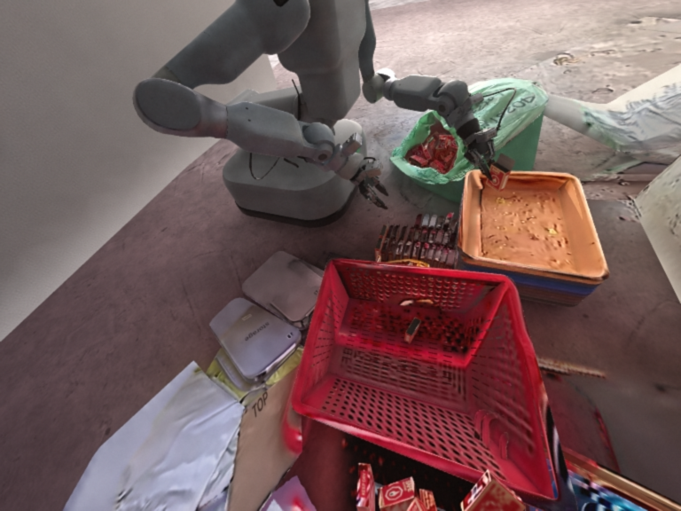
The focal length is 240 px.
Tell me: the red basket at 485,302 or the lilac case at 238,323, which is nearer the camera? the red basket
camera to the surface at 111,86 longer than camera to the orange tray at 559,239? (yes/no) yes
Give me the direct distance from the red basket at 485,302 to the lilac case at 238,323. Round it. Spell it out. eighty centimetres
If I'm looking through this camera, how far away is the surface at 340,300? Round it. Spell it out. eighty-three centimetres
